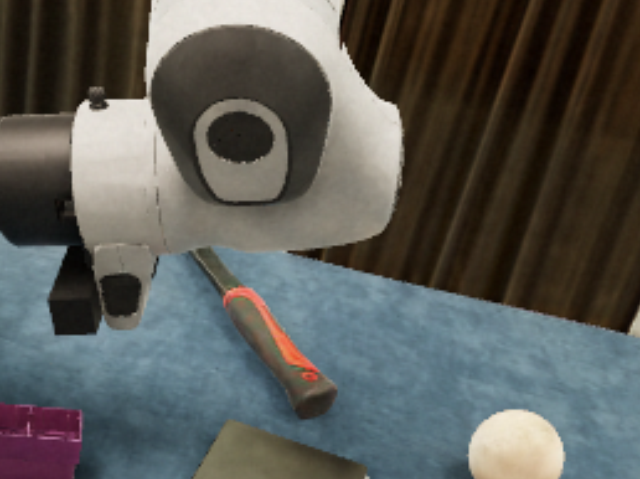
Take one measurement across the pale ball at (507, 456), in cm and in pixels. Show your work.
True size: about 6.1 cm
Edge pixels: (469, 456), (563, 456)
Size in the image = 563 - 469 = 94 px
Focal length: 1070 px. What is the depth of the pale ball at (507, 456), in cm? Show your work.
Depth = focal length * true size / size in the image = 1070 * 6.1 / 94 = 69.4 cm
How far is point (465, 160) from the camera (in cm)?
107.6
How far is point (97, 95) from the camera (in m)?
0.58
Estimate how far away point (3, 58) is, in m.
1.02
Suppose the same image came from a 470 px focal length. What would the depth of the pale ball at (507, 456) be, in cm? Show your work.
Depth = focal length * true size / size in the image = 470 * 6.1 / 94 = 30.5 cm
